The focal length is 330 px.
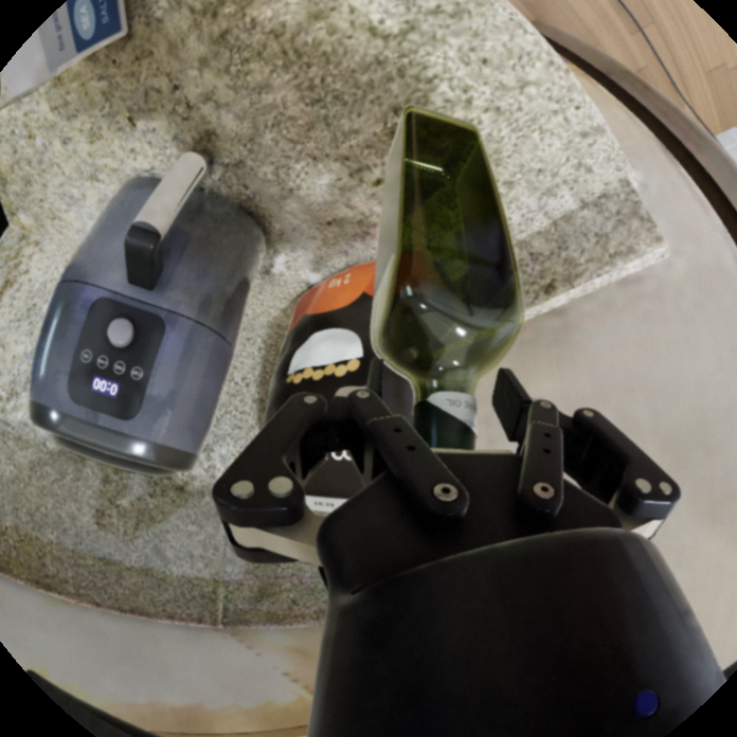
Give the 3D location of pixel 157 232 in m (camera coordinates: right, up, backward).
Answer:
(-0.172, 0.108, -0.210)

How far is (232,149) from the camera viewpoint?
10.69 inches

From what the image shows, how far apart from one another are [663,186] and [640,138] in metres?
0.094

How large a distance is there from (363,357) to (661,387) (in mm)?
306

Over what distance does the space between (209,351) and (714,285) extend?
0.484 m

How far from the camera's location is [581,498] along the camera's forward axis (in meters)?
0.073

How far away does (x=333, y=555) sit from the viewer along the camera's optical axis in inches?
2.46

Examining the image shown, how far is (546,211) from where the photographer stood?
31.1 cm

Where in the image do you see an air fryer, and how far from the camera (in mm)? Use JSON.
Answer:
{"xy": [114, 313], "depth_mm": 236}

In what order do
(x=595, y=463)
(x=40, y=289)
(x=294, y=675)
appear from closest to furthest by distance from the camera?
(x=595, y=463) → (x=294, y=675) → (x=40, y=289)

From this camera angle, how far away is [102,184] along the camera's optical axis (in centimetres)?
28.8

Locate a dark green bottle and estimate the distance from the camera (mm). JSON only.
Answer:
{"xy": [429, 195], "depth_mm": 166}

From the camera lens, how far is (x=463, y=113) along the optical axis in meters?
0.223

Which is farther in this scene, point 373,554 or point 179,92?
point 179,92

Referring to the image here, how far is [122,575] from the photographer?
1.110 ft

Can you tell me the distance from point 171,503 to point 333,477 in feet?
0.959

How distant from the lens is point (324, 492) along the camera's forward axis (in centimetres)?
39.5

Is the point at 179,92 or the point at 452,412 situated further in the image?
the point at 179,92

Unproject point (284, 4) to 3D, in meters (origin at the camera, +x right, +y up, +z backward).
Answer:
(-0.070, 0.279, -0.132)
